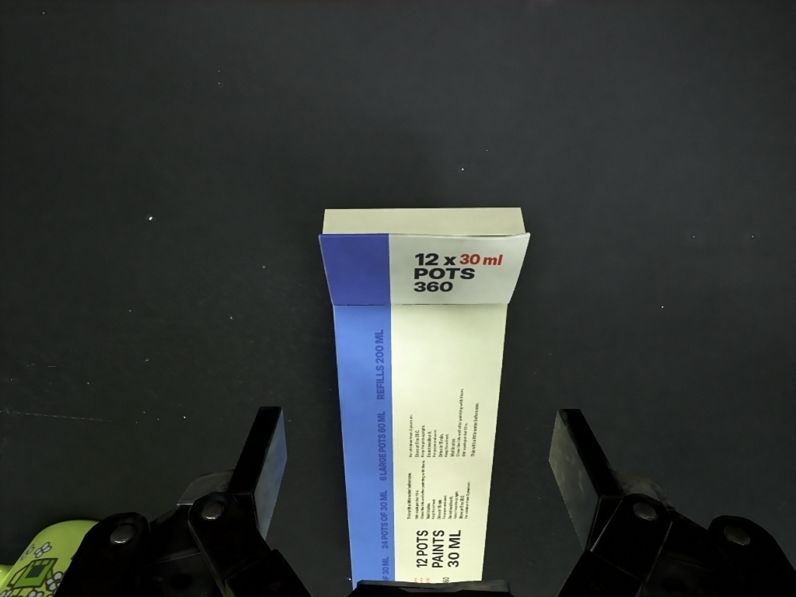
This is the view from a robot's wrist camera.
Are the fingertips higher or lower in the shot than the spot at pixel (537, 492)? higher
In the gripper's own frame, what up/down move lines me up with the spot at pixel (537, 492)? down by 13.3 cm
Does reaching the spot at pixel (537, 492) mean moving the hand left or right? right
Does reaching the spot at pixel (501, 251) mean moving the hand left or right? right
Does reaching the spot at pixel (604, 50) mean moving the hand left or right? right
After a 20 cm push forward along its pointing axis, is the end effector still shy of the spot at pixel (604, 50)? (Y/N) N
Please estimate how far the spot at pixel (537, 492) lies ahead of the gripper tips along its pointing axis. approximately 8.8 cm
